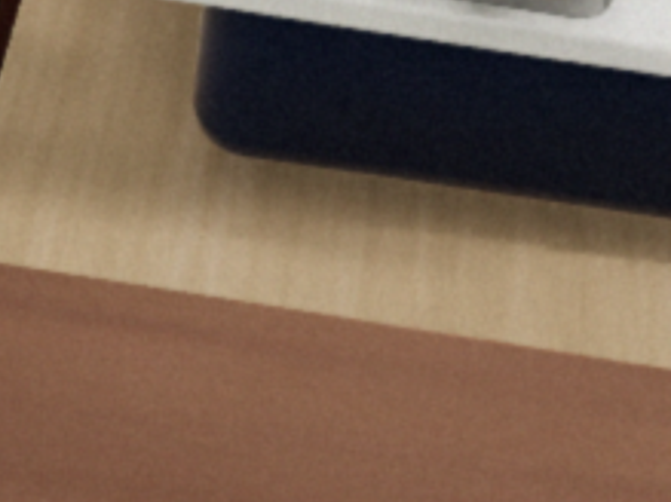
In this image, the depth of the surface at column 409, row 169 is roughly 43 cm.
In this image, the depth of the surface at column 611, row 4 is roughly 39 cm.
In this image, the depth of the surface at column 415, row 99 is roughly 41 cm.
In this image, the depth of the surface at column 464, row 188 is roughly 44 cm.
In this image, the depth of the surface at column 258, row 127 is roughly 42 cm.
